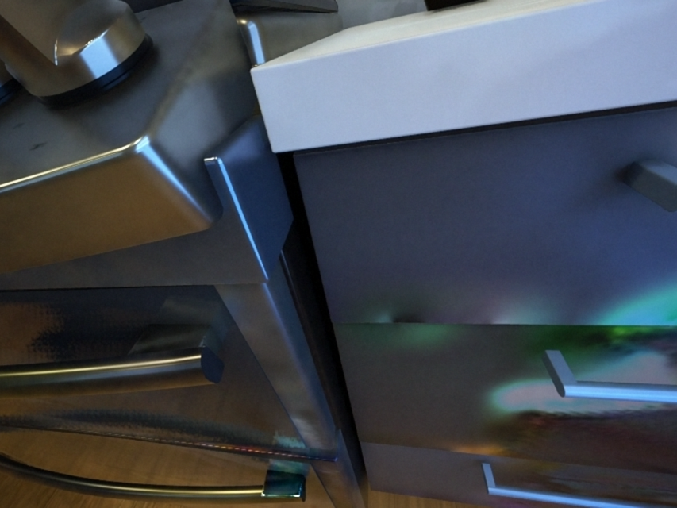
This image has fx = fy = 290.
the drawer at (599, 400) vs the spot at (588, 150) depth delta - 0.15 m
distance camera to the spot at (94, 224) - 0.10 m
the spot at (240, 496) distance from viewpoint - 0.36 m
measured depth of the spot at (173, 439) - 0.37 m
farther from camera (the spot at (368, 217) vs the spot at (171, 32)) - The spot at (368, 217)
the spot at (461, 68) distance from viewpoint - 0.12 m
